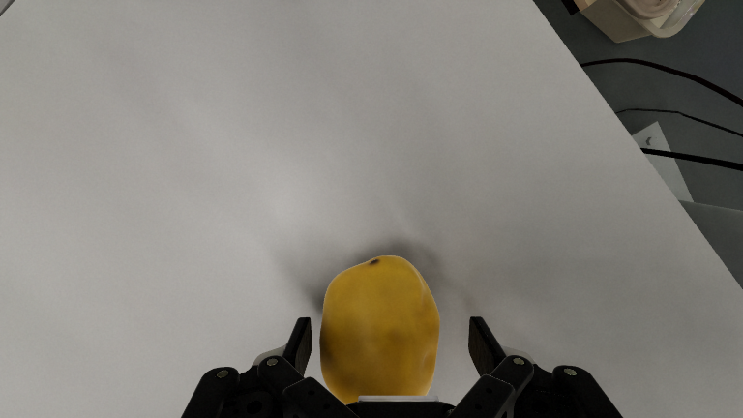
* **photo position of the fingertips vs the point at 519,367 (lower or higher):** Higher
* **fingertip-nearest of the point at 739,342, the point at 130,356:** The point at 130,356
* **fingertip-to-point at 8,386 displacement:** Left: 25 centimetres; down: 5 centimetres; forward: 1 centimetre
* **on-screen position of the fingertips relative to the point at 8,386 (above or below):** Above
